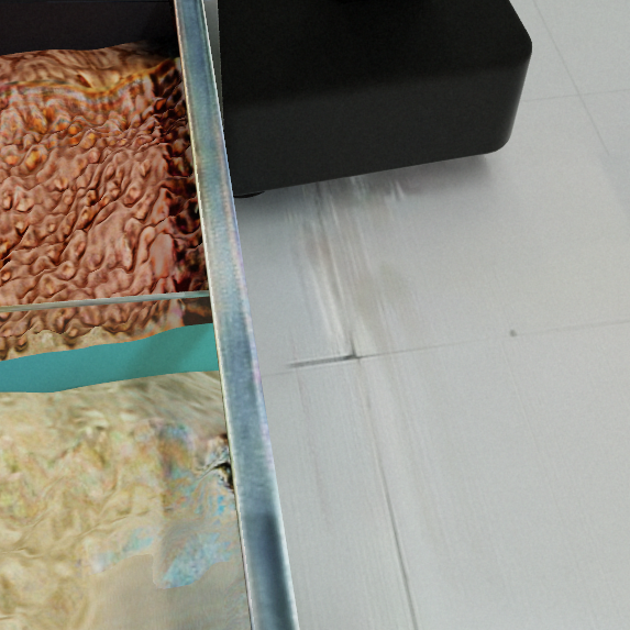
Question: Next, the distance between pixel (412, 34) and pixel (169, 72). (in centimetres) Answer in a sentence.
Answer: My estimate is 76 cm.

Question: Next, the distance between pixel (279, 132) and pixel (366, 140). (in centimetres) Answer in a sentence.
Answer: My estimate is 17 cm.

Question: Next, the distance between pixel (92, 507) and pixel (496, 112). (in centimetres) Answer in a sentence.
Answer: My estimate is 115 cm.

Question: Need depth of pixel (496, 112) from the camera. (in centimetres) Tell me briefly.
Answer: Somewhere near 168 cm.

